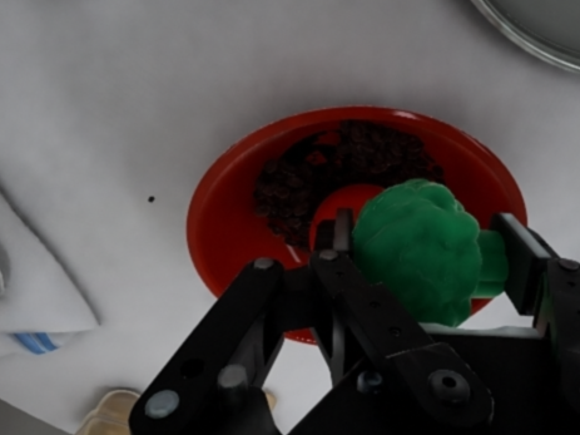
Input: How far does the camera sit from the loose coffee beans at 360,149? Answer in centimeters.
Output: The camera is 21.3 centimeters from the loose coffee beans at 360,149.
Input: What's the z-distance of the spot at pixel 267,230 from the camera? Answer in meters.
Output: About 0.253 meters.
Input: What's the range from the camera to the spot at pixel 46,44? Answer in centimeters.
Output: Looks like 20.5 centimeters.
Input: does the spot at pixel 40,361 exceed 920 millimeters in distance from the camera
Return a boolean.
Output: false
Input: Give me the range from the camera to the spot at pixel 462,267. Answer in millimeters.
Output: About 117 millimeters.
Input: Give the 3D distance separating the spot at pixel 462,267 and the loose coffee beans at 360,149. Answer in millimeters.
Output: My estimate is 109 millimeters.
